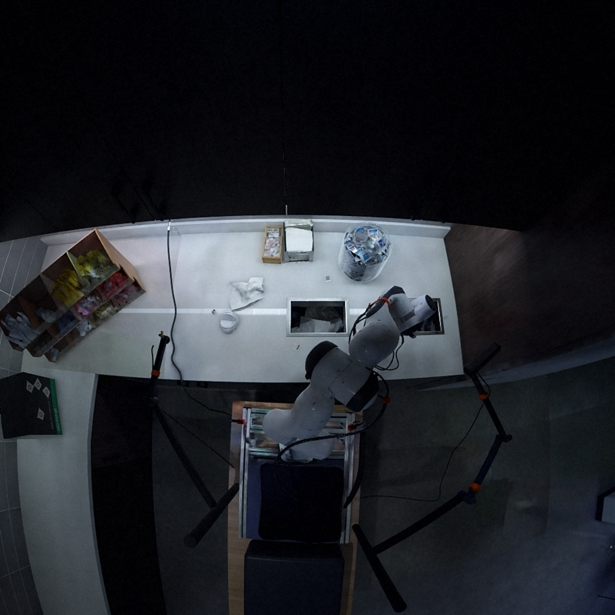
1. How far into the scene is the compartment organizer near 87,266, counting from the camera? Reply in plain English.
112.6 cm, roughly.
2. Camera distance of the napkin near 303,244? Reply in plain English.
Estimated at 143.9 cm.
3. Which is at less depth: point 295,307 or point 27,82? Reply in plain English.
Should be point 27,82.
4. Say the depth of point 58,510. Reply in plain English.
Point 58,510 sits about 105.5 cm away.
